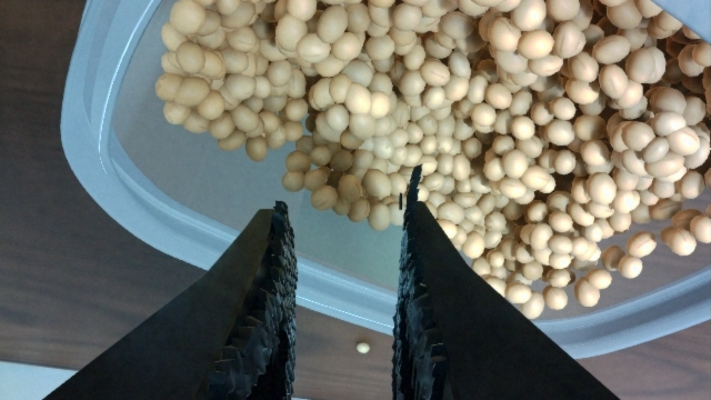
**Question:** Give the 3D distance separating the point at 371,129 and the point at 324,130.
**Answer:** About 0.013 meters apart.

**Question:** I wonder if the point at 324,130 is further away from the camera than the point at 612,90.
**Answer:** yep

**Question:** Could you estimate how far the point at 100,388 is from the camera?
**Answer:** I'd say 0.073 meters.

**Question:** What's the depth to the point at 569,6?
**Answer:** The camera is 0.123 meters from the point at 569,6.

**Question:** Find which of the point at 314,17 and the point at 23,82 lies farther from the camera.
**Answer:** The point at 23,82, by depth.

